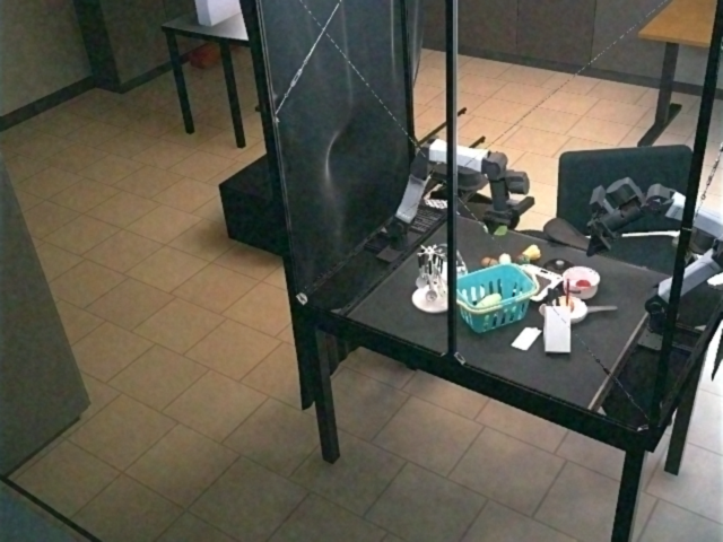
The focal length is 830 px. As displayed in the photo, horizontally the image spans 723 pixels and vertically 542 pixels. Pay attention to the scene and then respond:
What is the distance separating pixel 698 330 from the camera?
2.503 meters

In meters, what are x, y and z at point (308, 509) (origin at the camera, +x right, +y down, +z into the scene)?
(-0.192, 0.873, 3.022)

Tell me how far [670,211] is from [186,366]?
7.431 ft

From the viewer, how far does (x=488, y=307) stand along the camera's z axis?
2.491 metres

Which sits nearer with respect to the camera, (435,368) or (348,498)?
(435,368)

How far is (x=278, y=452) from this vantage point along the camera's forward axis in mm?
3260

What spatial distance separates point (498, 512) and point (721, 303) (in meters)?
1.055

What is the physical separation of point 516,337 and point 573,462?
2.684 ft

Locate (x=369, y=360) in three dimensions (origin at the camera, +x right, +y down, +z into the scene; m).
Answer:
(0.037, 0.397, 3.661)

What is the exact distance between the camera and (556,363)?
2457 millimetres

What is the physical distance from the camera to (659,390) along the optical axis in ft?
6.831

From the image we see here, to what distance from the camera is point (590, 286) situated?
2.696 m

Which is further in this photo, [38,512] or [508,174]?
[38,512]

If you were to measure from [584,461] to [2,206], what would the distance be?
2.300m

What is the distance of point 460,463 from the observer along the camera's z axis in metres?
3.149

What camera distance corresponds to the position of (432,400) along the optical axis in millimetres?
3434
